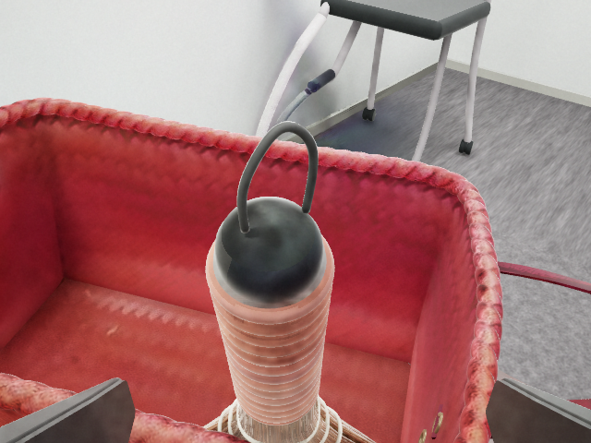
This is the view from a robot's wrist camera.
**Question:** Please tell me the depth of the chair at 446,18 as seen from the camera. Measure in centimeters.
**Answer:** Maybe 182.3 centimeters.

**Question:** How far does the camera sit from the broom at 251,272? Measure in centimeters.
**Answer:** 10.6 centimeters from the camera.

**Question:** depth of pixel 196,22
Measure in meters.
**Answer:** Approximately 1.721 meters.

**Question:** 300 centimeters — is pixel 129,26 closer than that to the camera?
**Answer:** Yes

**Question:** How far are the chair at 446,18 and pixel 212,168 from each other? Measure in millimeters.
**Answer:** My estimate is 1600 millimeters.

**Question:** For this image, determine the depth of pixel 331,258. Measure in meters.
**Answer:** 0.119 meters from the camera.

